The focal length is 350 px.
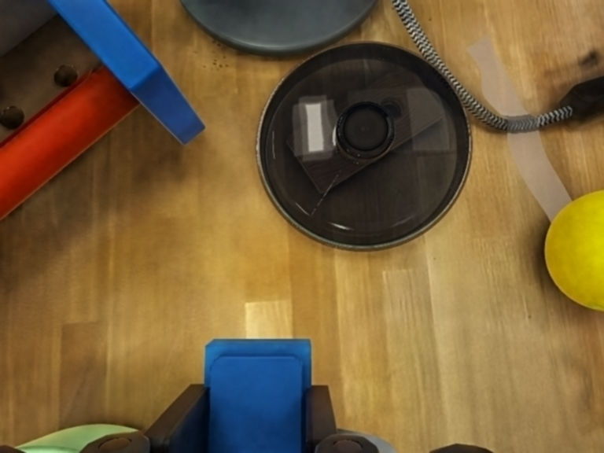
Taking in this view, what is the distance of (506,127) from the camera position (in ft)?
0.688

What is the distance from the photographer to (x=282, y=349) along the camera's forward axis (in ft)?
0.344

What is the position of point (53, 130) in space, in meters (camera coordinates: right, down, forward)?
(-0.104, -0.040, 0.147)

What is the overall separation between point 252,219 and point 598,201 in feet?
0.586

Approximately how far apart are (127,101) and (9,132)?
0.113m

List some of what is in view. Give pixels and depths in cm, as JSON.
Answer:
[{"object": "pot lid", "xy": [350, 110], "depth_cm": 17.6}, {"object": "lamp cable", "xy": [587, 97], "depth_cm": 19.7}]

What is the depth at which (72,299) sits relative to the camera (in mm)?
208

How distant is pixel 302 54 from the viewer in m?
0.224

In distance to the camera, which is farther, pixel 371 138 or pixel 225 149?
pixel 225 149

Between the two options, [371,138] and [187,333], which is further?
[187,333]

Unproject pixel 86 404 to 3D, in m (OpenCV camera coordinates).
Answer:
(-0.123, 0.101, 0.200)

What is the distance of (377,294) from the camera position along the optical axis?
204 millimetres

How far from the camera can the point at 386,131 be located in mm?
174

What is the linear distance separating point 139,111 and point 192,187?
0.061 meters

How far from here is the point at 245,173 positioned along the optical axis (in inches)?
8.48

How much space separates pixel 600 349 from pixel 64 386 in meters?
0.305

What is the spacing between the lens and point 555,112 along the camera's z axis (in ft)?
0.680
